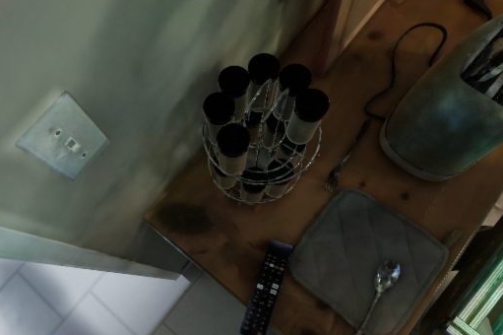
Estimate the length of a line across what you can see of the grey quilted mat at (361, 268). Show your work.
True size: about 21.2 cm
Endpoints: (333, 310), (399, 213)
Size in the image = sqrt((399 - 333)^2 + (310 - 213)^2) = 117 px
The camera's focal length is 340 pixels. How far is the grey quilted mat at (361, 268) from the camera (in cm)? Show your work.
Distance from the camera = focal length * true size / size in the image = 340 * 21.2 / 117 = 61.6 cm
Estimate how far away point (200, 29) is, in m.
0.430
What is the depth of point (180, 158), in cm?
65.0
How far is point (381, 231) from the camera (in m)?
0.615
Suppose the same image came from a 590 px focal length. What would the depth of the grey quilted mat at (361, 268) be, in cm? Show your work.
Distance from the camera = focal length * true size / size in the image = 590 * 21.2 / 117 = 106.9 cm
